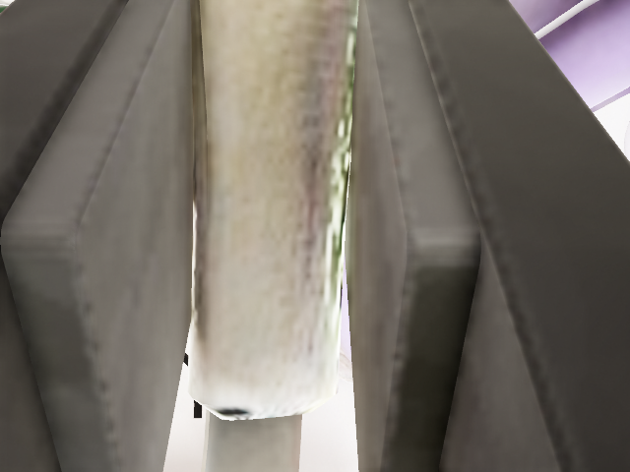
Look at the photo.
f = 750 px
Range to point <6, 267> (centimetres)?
3.1 centimetres
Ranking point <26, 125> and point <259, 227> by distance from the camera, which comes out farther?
Point <259, 227>
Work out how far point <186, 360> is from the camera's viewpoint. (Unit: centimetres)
43.7 centimetres
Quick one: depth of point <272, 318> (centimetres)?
6.3 centimetres
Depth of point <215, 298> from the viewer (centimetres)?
6.1 centimetres
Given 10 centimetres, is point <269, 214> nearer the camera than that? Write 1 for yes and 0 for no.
1
